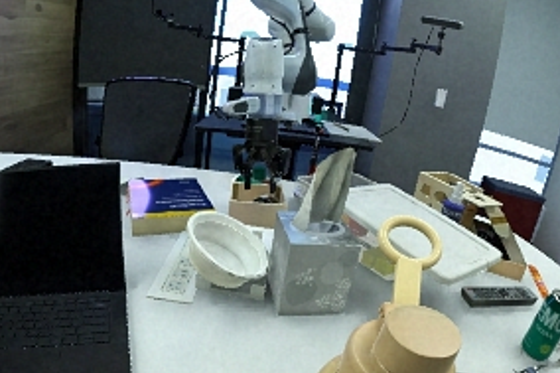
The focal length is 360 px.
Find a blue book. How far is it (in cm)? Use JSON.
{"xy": [182, 202], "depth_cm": 80.1}
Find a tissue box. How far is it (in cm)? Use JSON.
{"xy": [324, 279], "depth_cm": 53.5}
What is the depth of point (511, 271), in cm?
74.3
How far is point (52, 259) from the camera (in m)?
0.51
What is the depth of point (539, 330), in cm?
48.0
